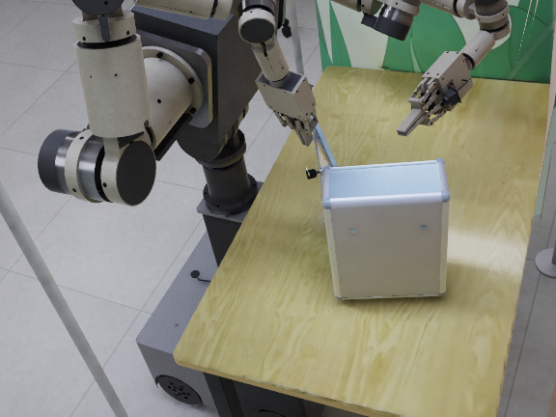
Say whether the rectangular box located at 401,214 is located less than 7 feet from the camera that shot this.
Answer: yes
Which sits in front relative to the camera, point 483,3 or point 230,220?
Answer: point 483,3
Which one is less deep in the scene, point 193,29 or point 48,259?
Answer: point 193,29
